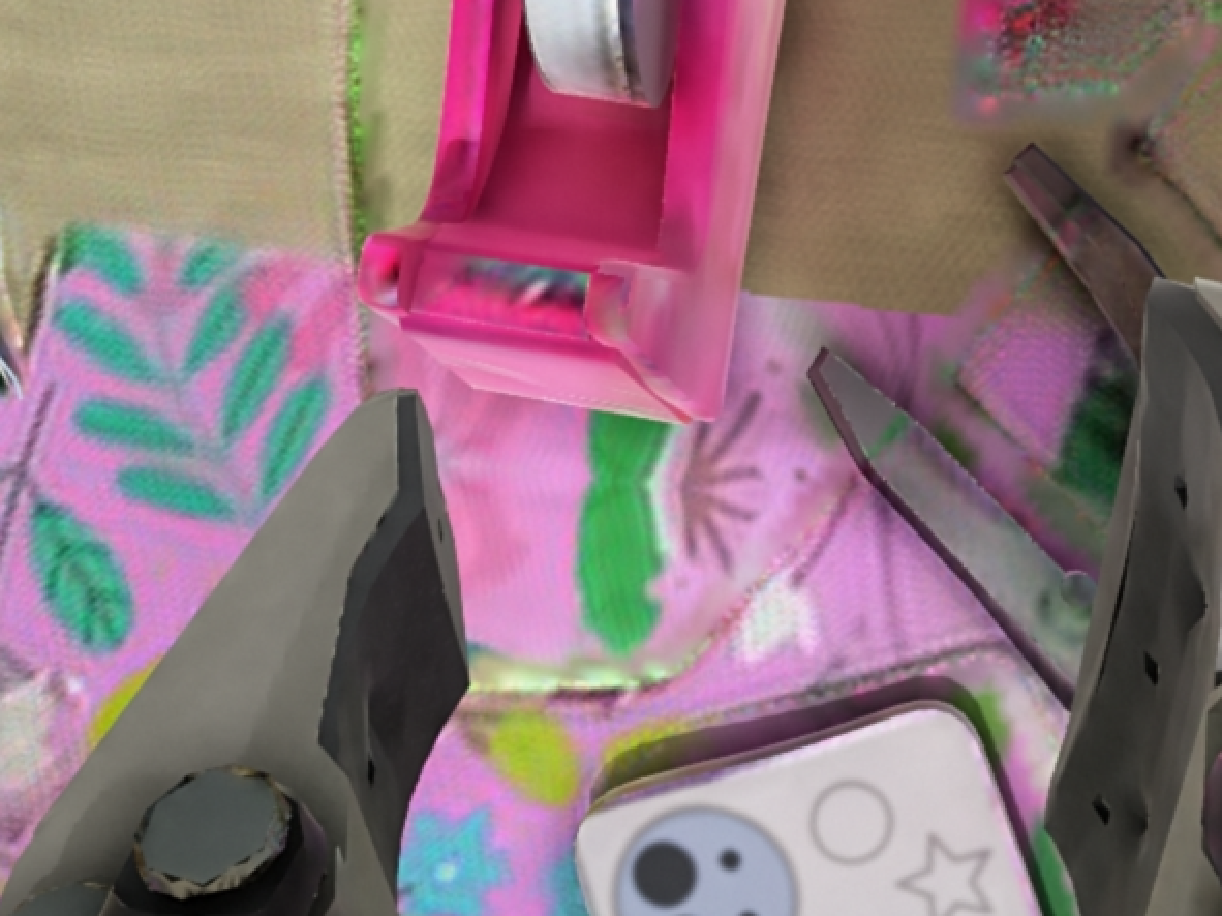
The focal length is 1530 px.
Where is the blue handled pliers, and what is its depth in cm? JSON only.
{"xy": [1107, 269], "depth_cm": 29.3}
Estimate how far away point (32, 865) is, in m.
0.09
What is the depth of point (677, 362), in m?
0.25
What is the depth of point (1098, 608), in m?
0.12
